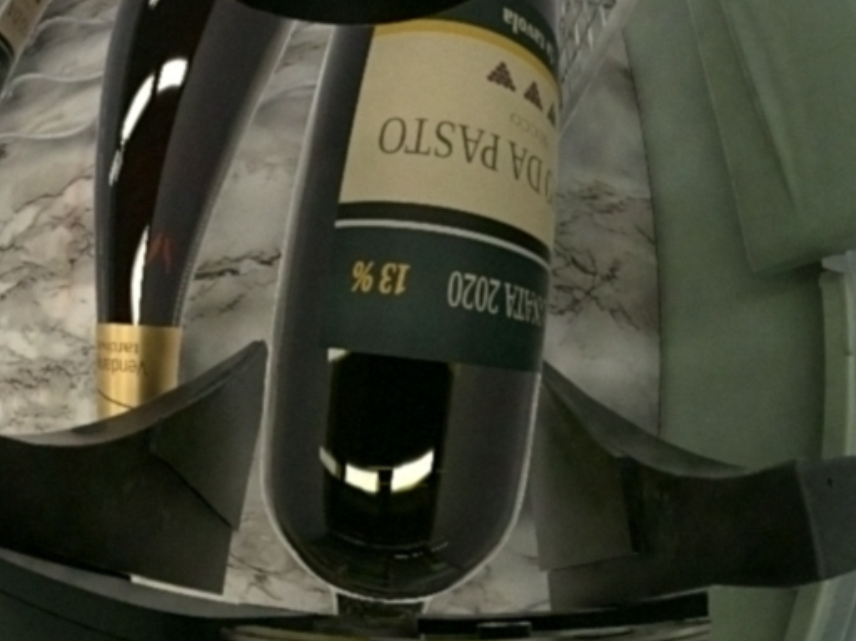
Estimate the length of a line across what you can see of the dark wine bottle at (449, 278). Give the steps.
Real span ≈ 6.5 cm
Opposite edges: (280, 261), (548, 288)
Span in pixels = √((548 - 280)² + (288 - 261)²) = 269 px
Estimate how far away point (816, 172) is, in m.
0.056
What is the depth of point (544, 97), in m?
0.101
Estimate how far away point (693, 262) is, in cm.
13.6
